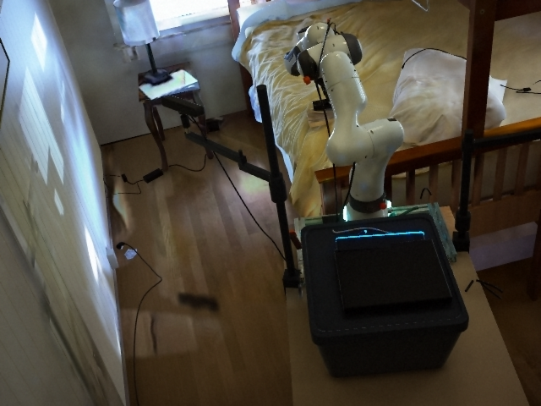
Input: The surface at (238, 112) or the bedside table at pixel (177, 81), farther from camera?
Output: the surface at (238, 112)
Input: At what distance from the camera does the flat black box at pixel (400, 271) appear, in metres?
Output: 1.70 meters
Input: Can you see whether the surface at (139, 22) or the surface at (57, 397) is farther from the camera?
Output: the surface at (139, 22)
